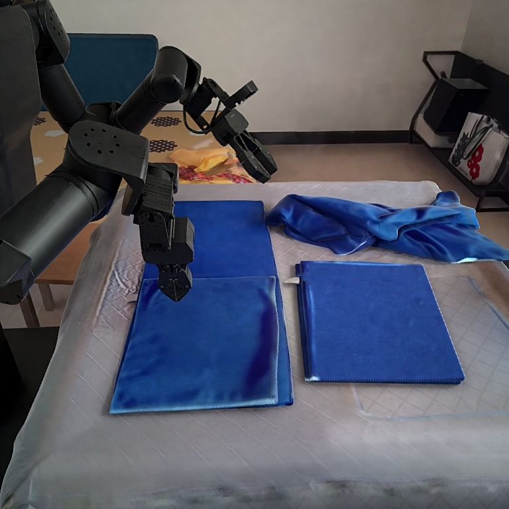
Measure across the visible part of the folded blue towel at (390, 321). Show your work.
Actual size ≈ 26.5 cm
Endpoints: (304, 321), (443, 321)
Apparent size = 443 − 304 = 139 px
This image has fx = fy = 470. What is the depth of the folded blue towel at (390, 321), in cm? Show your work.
Distance from the camera = focal length × actual size / apparent size = 470 × 26.5 / 139 = 89.6 cm
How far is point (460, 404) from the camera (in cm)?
75.3
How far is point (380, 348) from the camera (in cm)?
83.7
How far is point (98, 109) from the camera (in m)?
1.209
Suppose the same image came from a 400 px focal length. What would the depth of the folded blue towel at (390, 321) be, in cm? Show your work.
Distance from the camera = focal length × actual size / apparent size = 400 × 26.5 / 139 = 76.3 cm
